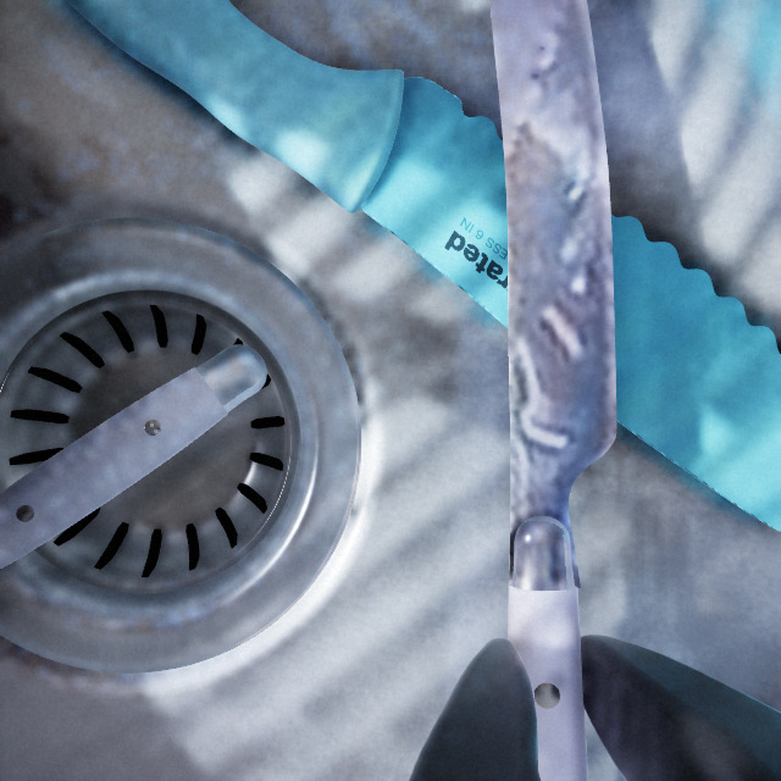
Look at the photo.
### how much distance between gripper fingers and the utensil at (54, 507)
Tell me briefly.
Measured at the fingertips, my distance to the utensil at (54, 507) is 117 mm.

